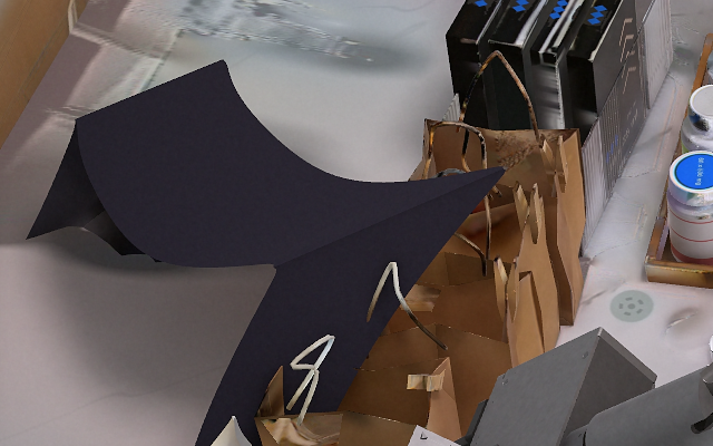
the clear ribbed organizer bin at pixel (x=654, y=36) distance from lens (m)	2.1
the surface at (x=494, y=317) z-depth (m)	1.8
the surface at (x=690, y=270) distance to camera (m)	2.0
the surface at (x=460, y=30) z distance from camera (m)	2.0
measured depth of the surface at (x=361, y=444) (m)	1.8
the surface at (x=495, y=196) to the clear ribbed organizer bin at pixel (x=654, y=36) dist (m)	0.3
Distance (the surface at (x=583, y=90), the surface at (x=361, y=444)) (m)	0.4
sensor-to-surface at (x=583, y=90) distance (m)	2.0
